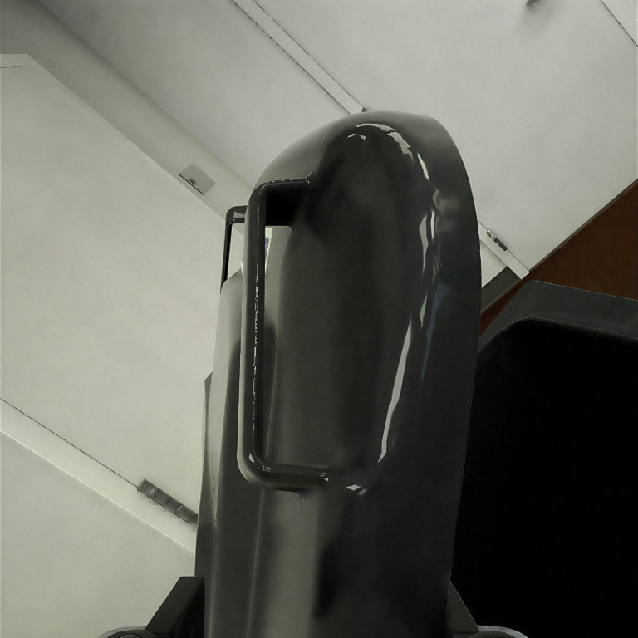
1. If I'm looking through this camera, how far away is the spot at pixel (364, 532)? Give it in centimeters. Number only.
12.7
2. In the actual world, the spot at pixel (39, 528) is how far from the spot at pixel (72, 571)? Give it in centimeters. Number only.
7.8
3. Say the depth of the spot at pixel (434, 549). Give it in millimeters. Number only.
128
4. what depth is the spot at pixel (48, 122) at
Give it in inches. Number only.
62.4
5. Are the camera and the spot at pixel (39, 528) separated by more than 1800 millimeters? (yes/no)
No
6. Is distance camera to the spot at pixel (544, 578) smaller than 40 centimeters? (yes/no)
No
